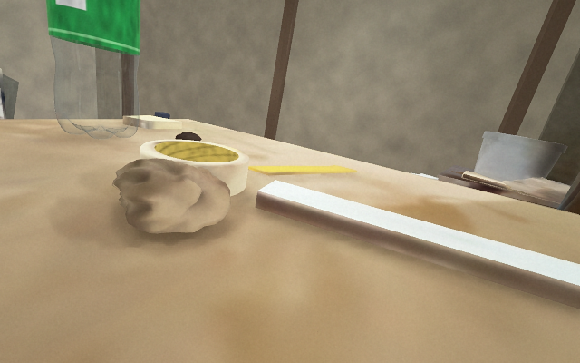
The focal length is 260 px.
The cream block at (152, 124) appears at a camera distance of 46cm.
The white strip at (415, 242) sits 19cm from the camera.
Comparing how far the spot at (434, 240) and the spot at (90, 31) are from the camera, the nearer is the spot at (434, 240).
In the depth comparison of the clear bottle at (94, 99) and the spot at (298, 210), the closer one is the spot at (298, 210).
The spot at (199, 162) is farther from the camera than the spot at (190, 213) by 6cm.
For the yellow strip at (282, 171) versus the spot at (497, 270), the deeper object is the yellow strip at (282, 171).
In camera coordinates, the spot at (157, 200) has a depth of 15cm.
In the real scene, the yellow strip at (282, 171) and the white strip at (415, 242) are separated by 19cm, point to point.
